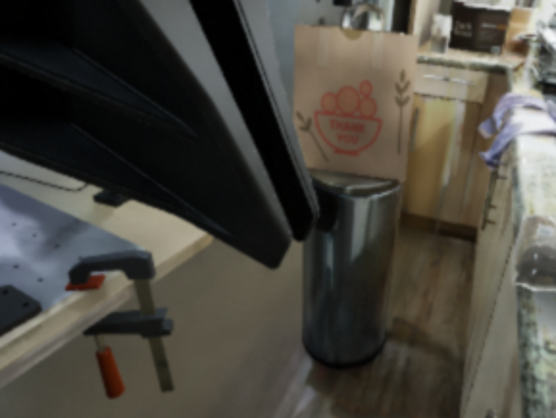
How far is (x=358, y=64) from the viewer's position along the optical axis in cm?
92.6

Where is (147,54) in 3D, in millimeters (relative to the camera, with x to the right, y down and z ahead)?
(-26, -33, 94)

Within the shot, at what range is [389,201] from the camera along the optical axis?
1.050 meters

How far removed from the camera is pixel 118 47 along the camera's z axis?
0.097 metres

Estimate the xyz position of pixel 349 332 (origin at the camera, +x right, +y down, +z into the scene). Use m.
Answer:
(0.228, 0.368, 1.269)

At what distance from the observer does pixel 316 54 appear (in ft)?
3.110

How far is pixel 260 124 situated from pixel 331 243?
3.374 feet

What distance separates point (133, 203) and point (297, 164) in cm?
72.8

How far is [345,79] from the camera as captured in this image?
952 mm

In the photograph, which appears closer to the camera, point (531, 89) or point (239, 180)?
point (239, 180)

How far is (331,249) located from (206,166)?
104.7cm

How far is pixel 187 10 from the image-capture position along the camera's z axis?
86 millimetres

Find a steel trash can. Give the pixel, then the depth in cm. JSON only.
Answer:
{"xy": [362, 268], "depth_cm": 114.1}

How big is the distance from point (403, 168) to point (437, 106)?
752 millimetres

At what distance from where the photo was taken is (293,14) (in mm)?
1572

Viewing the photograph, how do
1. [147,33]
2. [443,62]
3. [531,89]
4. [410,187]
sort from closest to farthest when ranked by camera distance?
1. [147,33]
2. [531,89]
3. [443,62]
4. [410,187]

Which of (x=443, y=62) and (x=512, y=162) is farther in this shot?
(x=443, y=62)

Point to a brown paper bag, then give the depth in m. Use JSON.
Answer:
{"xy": [339, 78], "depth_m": 0.954}

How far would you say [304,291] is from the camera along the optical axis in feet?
4.325
